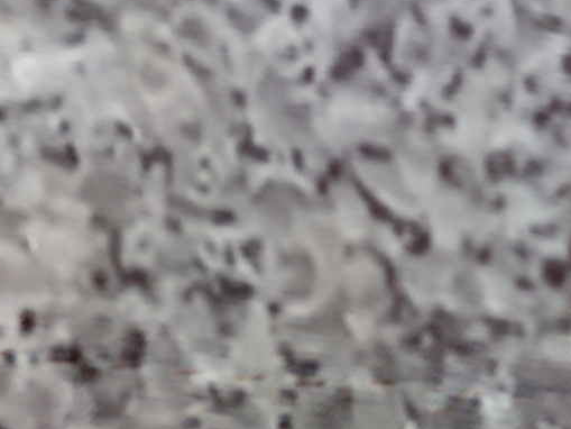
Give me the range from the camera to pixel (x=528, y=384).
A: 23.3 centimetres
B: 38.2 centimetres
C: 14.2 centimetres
A
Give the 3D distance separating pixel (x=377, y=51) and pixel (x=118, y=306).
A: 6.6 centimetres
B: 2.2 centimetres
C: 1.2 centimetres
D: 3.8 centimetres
A
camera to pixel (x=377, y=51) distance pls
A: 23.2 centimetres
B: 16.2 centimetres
A
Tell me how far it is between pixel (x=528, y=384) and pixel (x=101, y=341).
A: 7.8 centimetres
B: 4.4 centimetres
A
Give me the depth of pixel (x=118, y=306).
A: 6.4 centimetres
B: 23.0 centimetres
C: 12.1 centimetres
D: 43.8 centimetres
B
